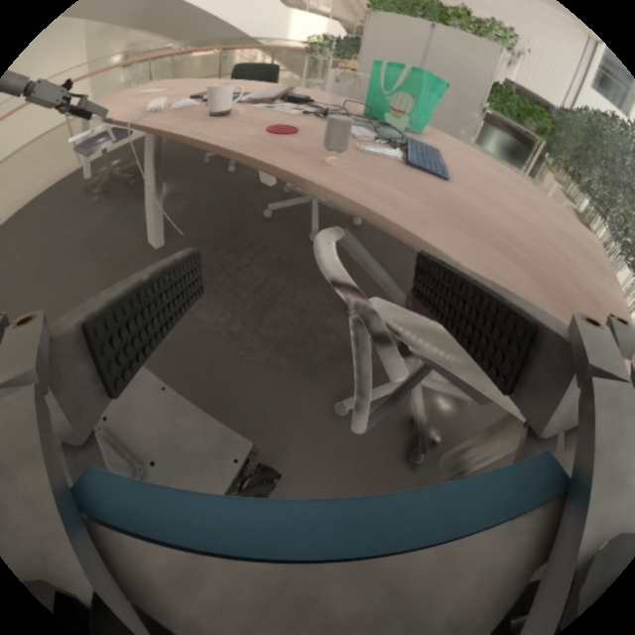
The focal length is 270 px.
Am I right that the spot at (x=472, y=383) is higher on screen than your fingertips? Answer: No
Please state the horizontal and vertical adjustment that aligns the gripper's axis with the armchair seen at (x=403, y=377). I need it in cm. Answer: Right: 12.3 cm; down: 18.3 cm
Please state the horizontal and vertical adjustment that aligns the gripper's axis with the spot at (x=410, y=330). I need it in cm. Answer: Right: 17.9 cm; down: 18.5 cm
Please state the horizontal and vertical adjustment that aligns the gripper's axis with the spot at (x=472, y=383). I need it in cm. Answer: Right: 28.6 cm; down: 25.2 cm
